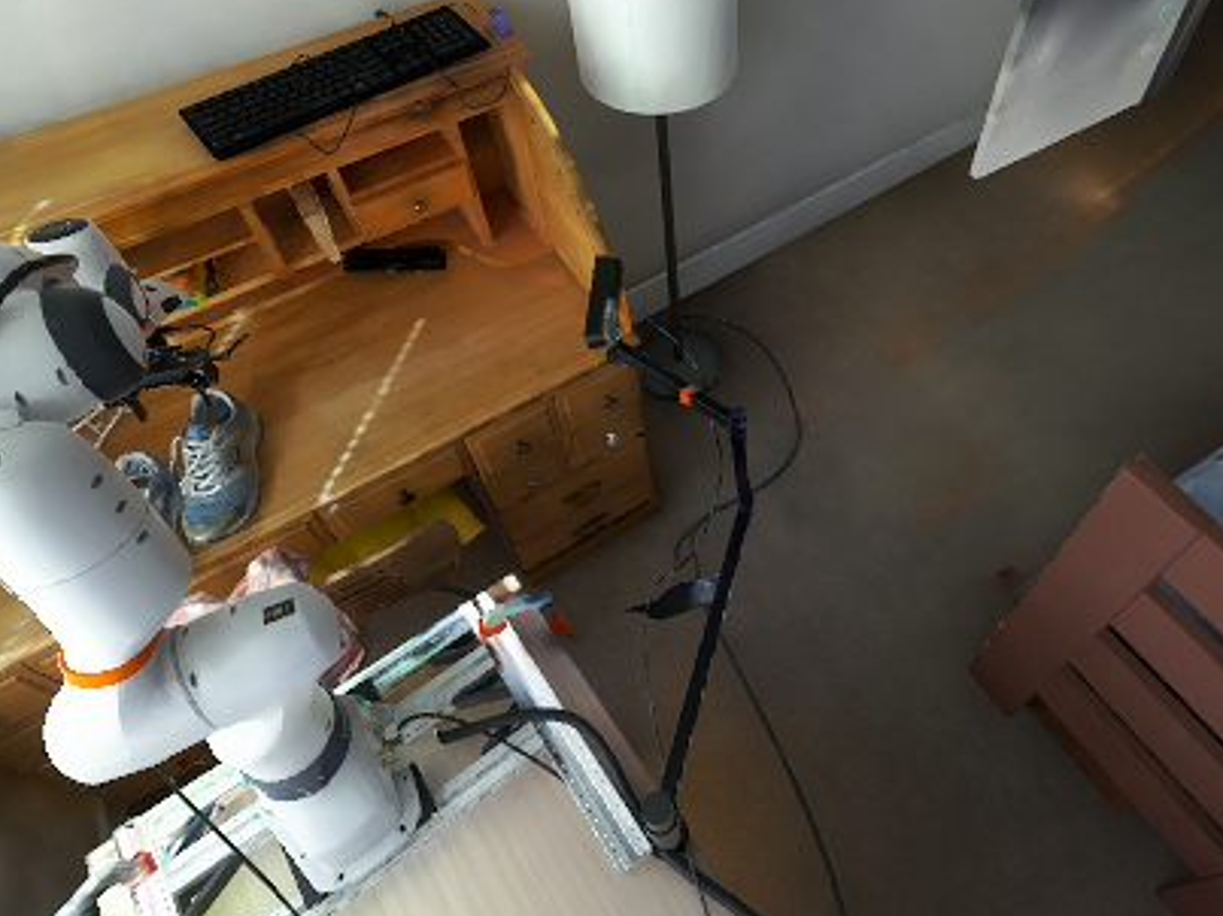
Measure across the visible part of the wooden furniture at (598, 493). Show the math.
Actual span ≈ 34.9 cm
Edges: (510, 541), (649, 466)
Apparent span = √((649 − 510)² + (541 − 466)²) = 158 px
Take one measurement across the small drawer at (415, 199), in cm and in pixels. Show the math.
Actual span ≈ 20.8 cm
Edges: (358, 222), (470, 177)
Apparent span = √((470 − 358)² + (222 − 177)²) = 121 px
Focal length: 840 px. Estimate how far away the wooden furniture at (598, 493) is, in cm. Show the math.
Distance = focal length × actual span ÷ apparent span = 840 × 34.9 ÷ 158 = 185.5 cm
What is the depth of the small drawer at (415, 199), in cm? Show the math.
Distance = focal length × actual span ÷ apparent span = 840 × 20.8 ÷ 121 = 144.4 cm
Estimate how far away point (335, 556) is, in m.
1.57
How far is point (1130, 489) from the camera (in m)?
1.17
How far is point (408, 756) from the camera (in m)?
1.04
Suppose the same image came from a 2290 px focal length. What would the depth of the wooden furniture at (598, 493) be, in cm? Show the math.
Distance = focal length × actual span ÷ apparent span = 2290 × 34.9 ÷ 158 = 505.8 cm
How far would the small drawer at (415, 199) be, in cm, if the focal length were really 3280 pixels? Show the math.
Distance = focal length × actual span ÷ apparent span = 3280 × 20.8 ÷ 121 = 563.8 cm
